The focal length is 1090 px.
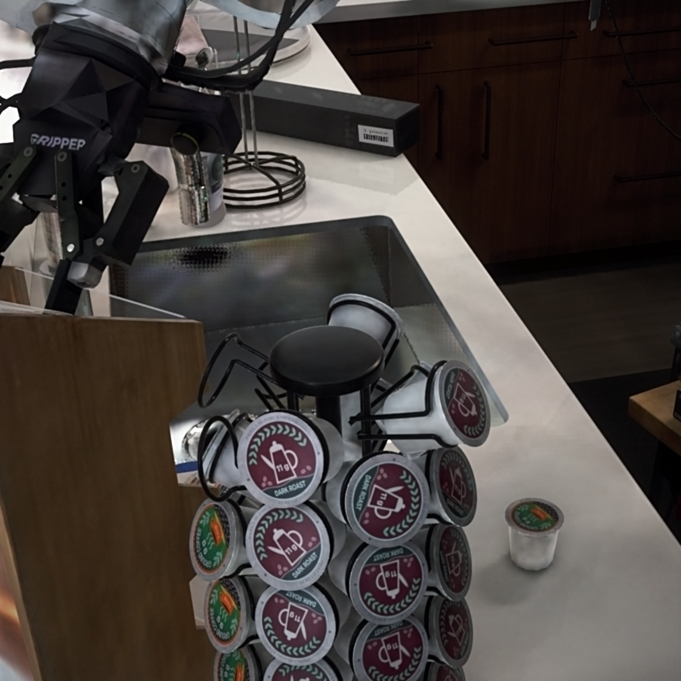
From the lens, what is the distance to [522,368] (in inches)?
48.51

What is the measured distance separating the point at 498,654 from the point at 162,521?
31.6cm

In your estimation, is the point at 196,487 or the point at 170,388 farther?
the point at 196,487

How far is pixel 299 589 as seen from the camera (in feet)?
2.064

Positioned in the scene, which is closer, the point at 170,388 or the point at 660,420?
the point at 170,388

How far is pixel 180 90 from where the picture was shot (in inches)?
28.16

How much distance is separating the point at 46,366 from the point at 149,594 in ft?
0.693

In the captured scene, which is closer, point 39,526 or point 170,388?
point 39,526

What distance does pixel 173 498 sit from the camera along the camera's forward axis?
0.721 meters

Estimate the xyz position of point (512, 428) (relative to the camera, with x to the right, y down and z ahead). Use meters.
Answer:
(0.179, 0.091, 1.135)

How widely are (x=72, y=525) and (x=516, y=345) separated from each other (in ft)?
2.431

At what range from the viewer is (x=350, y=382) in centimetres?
60.0

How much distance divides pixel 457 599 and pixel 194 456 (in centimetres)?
77.9

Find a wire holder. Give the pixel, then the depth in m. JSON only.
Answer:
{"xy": [301, 174], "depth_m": 1.670}

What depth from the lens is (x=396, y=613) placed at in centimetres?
62.2

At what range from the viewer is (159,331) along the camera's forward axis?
0.663 metres

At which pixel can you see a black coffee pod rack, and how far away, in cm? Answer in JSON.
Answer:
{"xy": [299, 361], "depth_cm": 61.6}

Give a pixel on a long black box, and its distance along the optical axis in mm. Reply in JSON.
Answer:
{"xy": [290, 108], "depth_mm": 1866}

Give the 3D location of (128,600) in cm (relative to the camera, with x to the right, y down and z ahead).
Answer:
(-13.7, 16.9, 70.6)

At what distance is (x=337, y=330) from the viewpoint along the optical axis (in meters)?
0.644
